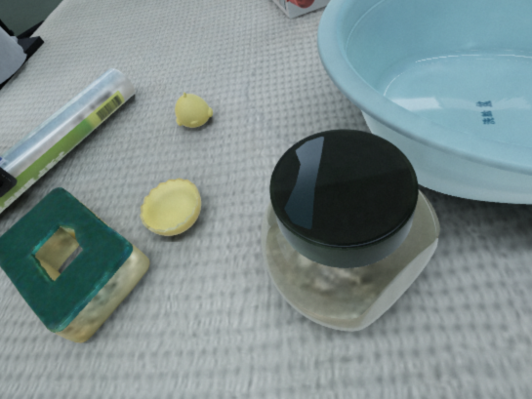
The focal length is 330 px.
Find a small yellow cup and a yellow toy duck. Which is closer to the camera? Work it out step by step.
Small yellow cup: at (175, 216), depth: about 26.8 cm
Yellow toy duck: at (194, 107), depth: about 31.5 cm
Comparison: 26.8 < 31.5
Closer to the camera: small yellow cup
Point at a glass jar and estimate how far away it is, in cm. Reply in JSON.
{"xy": [369, 287], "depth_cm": 14.1}
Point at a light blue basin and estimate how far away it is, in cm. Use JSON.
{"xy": [433, 45], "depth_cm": 32.0}
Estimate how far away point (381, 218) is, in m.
0.129
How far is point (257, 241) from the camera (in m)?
0.244
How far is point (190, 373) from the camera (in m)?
0.198
